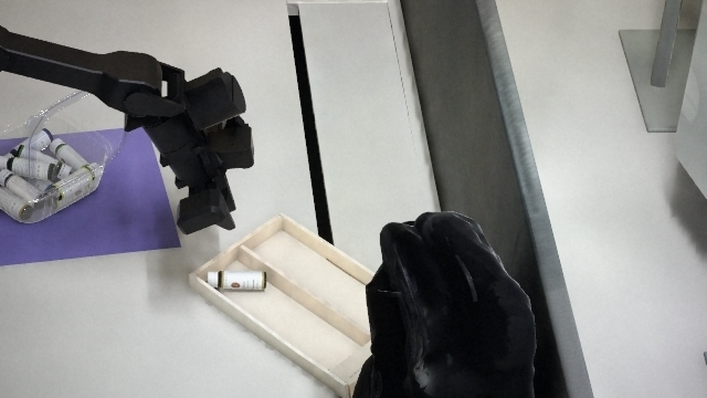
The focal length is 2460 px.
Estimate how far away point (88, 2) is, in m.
3.73
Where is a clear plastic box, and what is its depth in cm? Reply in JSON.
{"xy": [82, 128], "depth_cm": 326.2}
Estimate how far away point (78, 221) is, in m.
3.36
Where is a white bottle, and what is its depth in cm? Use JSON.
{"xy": [248, 278], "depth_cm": 326.8}
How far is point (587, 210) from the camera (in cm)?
345.5
